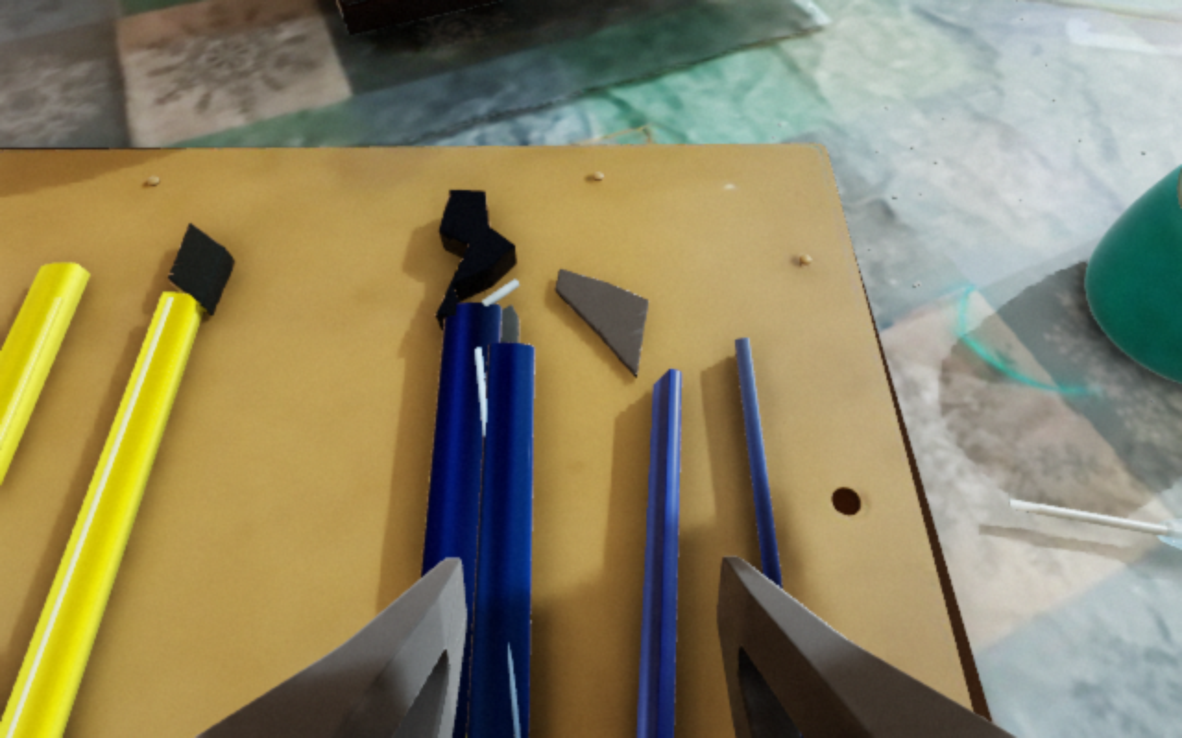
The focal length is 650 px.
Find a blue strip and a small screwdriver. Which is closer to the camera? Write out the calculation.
Blue strip: at (499, 595), depth ≈ 15.7 cm
Small screwdriver: at (1168, 530), depth ≈ 19.4 cm
Compare the depths: 15.7 < 19.4
Closer: blue strip
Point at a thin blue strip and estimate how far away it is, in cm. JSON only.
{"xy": [658, 672], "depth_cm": 14.9}
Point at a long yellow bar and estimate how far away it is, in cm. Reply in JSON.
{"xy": [85, 604], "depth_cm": 15.9}
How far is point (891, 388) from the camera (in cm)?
20.1
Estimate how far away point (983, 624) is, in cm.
18.8
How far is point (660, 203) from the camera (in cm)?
23.7
